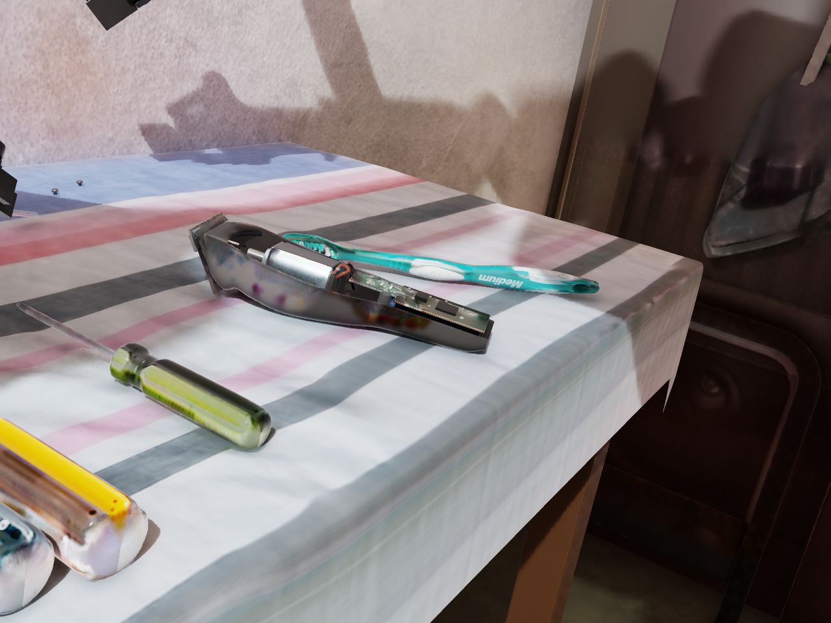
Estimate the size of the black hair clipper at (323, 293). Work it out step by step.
Actual size ≈ 14.1 cm
Opposite edges: (190, 243), (475, 351)
Size in the image = √((475 - 190)² + (351 - 243)²) = 305 px
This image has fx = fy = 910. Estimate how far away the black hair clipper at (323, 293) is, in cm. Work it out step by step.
Distance from the camera = focal length · actual size / size in the image = 910 · 14.1 / 305 = 42.1 cm
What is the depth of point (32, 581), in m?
0.21
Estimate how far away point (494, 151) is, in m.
1.21
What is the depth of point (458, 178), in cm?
114.6
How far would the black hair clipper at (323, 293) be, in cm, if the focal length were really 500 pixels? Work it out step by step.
Distance from the camera = focal length · actual size / size in the image = 500 · 14.1 / 305 = 23.1 cm
